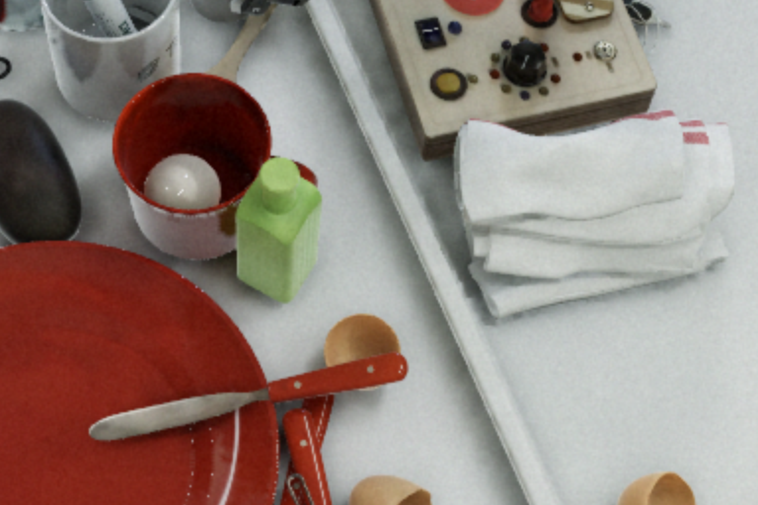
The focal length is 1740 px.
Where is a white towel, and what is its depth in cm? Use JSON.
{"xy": [605, 204], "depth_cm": 98.9}
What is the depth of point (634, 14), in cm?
112.2
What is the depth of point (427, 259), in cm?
101.5
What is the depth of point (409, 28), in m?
1.091
